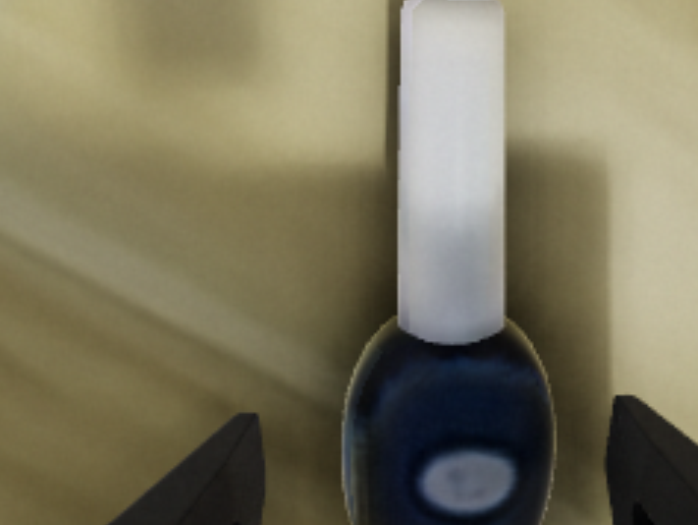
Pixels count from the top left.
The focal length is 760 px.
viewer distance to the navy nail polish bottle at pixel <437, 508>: 11.5 centimeters.
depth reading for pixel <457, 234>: 10.5 centimeters.
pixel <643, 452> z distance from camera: 9.2 centimeters.
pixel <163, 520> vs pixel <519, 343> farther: Pixel <519, 343>.
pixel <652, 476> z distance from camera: 8.8 centimeters.
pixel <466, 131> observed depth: 10.2 centimeters.
